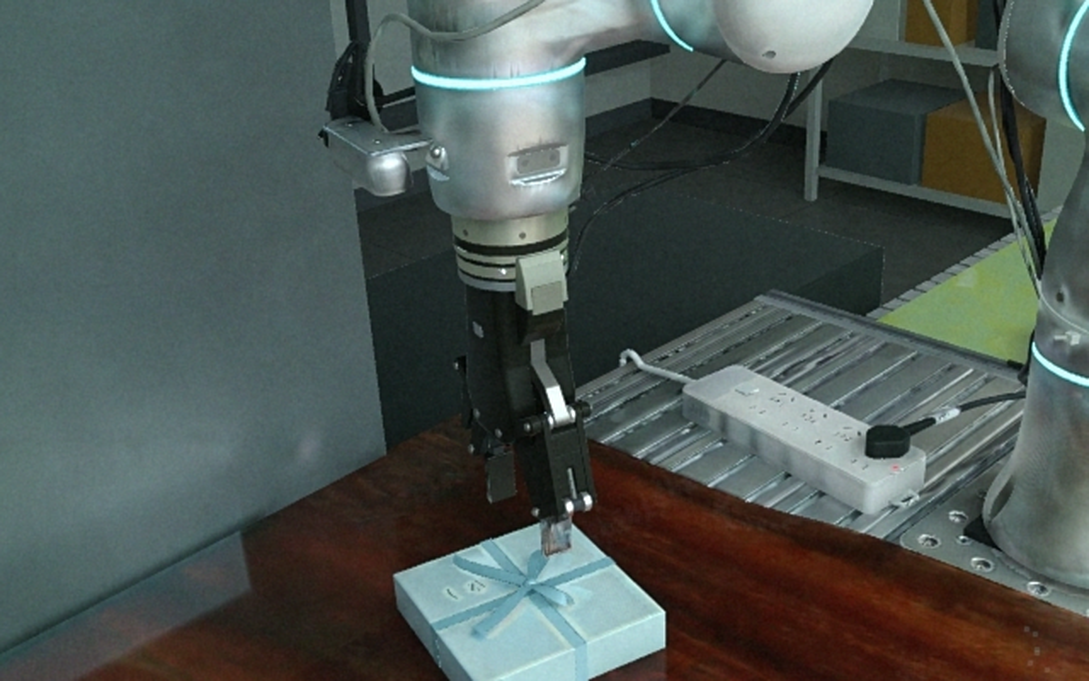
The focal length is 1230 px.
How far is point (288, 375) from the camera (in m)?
1.049
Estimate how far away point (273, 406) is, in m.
1.046
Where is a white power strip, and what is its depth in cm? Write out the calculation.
Position in the image: (792, 424)
Edge pixels: (686, 384), (915, 492)
Size in pixels = sqrt((915 - 686)**2 + (492 - 384)**2) = 253 px
True size ~ 24.2 cm
Distance = focal length * true size / size in pixels = 1230 * 24.2 / 253 = 117.7 cm
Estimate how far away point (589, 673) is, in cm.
85.9
